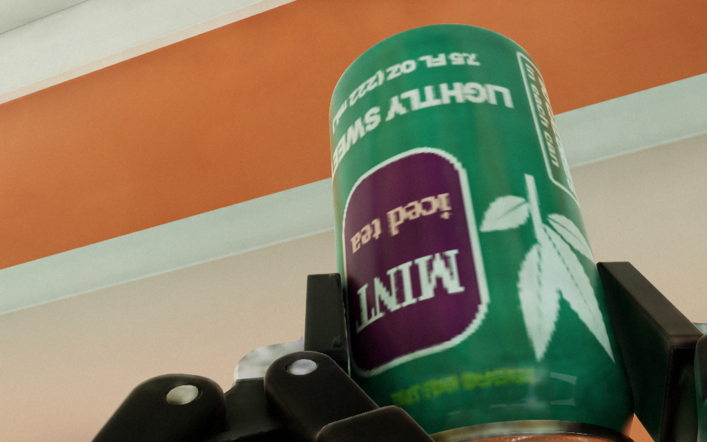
Operator: Which one is more in the foreground, the spot at pixel (128,383) or the spot at pixel (221,322)? Reply in plain English.
Robot: I'd say the spot at pixel (221,322).
Operator: Depth of the spot at pixel (434,431) from the viewer? Reply in plain English.
Robot: Somewhere near 12.9 cm.
Operator: Tell me the distance from the viewpoint to the spot at pixel (250,27). Reply in plain English.
Robot: 71.3 cm, roughly.
Operator: Depth order question: does the spot at pixel (562,432) come after the spot at pixel (270,318) going away from the camera?
Robot: no
Operator: Does the spot at pixel (629,69) lie beyond 100 cm of the camera?
Robot: no
